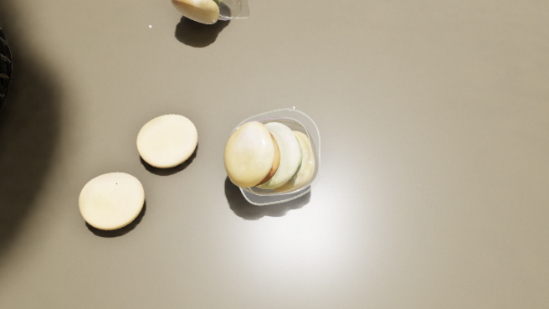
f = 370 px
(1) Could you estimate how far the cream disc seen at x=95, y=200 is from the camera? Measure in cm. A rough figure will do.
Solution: 14
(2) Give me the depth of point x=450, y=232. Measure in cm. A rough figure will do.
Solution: 14
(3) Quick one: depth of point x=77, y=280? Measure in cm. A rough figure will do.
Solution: 13
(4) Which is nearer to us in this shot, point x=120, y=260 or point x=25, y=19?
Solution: point x=120, y=260
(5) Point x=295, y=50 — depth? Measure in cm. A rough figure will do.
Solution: 18
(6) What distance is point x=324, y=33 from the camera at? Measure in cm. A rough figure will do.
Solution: 19
